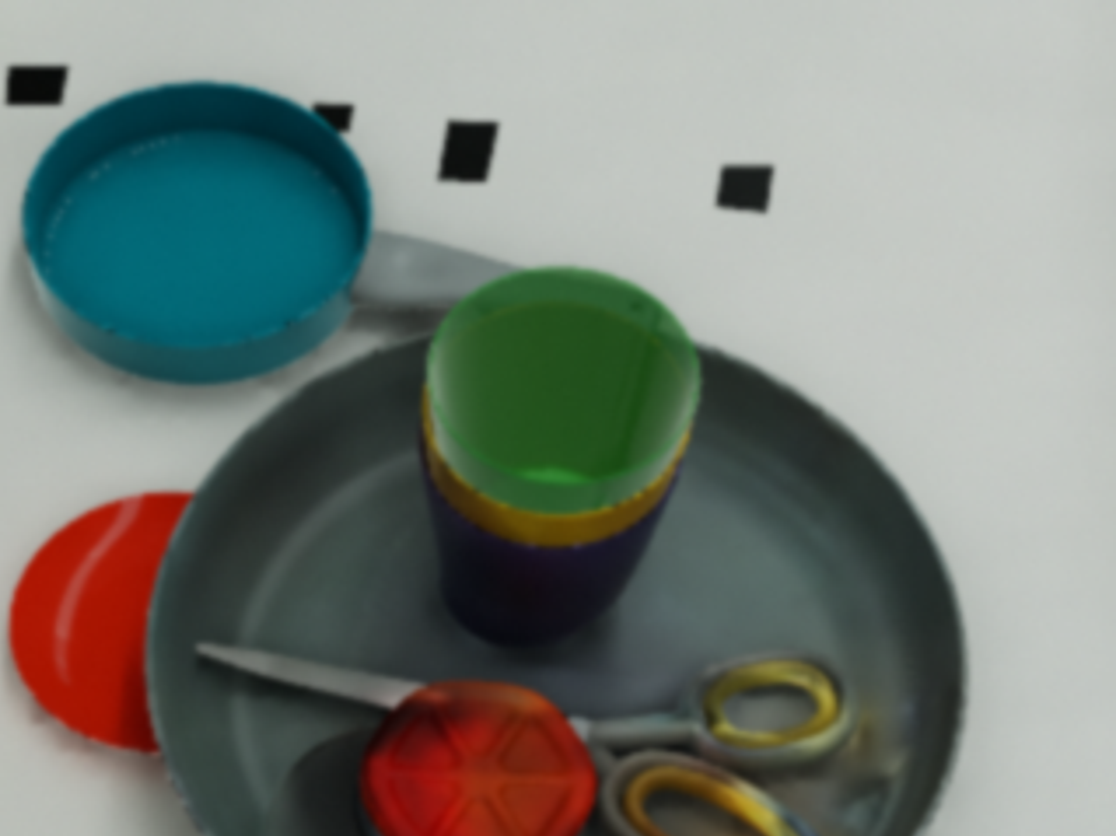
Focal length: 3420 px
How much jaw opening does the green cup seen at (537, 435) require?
The breadth of the green cup seen at (537, 435) is about 7.9 cm.
